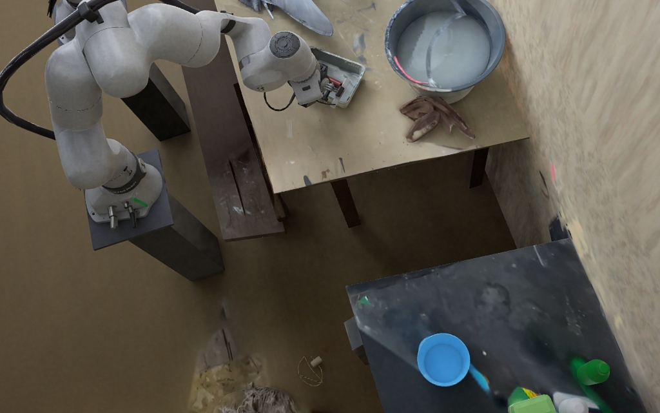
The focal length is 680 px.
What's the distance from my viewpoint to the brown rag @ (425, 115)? 1.82m.
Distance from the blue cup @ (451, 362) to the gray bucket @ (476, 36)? 0.84m.
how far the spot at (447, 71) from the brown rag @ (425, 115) 0.13m.
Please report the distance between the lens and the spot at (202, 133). 2.25m.
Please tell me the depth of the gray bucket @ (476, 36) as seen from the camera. 1.77m.
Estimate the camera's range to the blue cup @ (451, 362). 1.68m.
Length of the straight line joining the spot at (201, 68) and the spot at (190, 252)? 0.64m.
